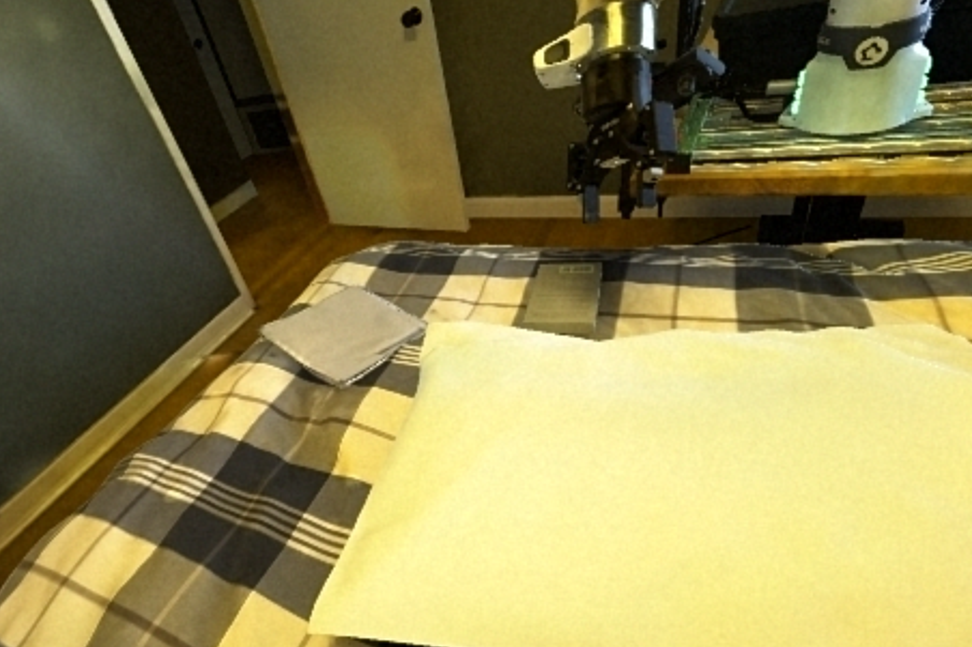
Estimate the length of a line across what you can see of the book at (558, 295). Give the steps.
Actual size ≈ 10.4 cm
Endpoints: (531, 293), (597, 300)
Apparent size = √((597 - 531)² + (300 - 293)²) = 66 px
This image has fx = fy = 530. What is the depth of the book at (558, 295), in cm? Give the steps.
Depth = focal length × actual size / apparent size = 530 × 10.4 / 66 = 83.5 cm
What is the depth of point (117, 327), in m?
1.899
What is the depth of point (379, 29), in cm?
211.8
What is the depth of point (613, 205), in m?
2.299
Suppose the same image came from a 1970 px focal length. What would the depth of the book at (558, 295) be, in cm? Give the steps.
Depth = focal length × actual size / apparent size = 1970 × 10.4 / 66 = 310.4 cm
